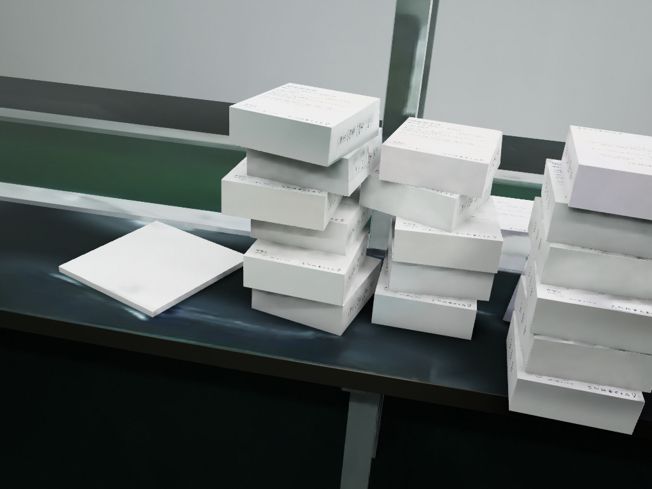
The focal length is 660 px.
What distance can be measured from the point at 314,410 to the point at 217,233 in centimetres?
91.9

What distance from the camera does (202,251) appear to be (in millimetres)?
924

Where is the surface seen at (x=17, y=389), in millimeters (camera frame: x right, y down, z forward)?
(-833, 391, 1774)

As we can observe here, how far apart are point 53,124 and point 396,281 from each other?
3.057 ft

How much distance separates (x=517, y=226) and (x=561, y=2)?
213.9 centimetres

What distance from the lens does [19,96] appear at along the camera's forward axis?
1574mm

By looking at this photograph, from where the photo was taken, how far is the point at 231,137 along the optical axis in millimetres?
710

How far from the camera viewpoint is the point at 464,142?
77.5 centimetres

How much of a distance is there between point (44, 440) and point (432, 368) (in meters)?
1.246

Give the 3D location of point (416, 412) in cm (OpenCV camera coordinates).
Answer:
(24.7, 45.9, 179.8)

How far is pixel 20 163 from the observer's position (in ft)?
3.893

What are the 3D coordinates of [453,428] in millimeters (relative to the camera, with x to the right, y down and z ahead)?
(340, 490, 1752)

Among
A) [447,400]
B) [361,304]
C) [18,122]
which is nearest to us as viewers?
[447,400]

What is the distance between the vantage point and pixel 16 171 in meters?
1.154

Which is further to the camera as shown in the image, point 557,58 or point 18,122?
point 557,58

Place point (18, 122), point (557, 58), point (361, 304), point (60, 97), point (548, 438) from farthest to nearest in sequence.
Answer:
point (557, 58)
point (548, 438)
point (60, 97)
point (18, 122)
point (361, 304)

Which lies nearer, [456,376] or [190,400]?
[456,376]

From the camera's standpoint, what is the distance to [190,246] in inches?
36.90

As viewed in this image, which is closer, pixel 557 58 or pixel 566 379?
pixel 566 379

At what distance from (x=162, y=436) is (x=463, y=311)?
3.699 ft

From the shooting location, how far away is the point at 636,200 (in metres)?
0.599

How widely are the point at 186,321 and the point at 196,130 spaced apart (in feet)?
2.425

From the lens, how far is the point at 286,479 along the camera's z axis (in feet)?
5.109
